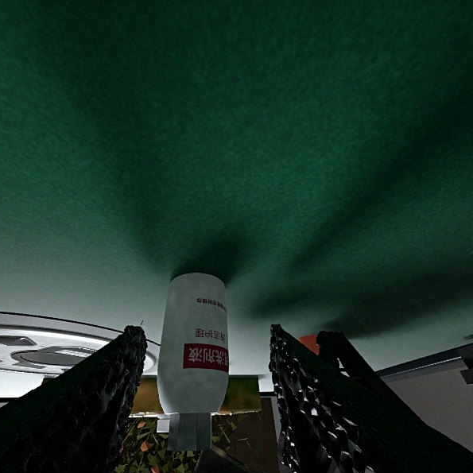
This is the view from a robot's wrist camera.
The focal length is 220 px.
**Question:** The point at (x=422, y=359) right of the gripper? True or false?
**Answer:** True.

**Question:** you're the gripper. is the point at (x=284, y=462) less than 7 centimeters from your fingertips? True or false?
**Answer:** False.

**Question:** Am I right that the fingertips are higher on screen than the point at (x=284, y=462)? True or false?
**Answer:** True.

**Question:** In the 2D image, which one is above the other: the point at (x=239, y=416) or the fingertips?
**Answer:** The fingertips.

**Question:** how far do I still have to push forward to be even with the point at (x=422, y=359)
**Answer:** 4.2 inches.

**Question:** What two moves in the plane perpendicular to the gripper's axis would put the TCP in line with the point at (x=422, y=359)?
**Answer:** Right by 9.5 inches, down by 5.6 inches.

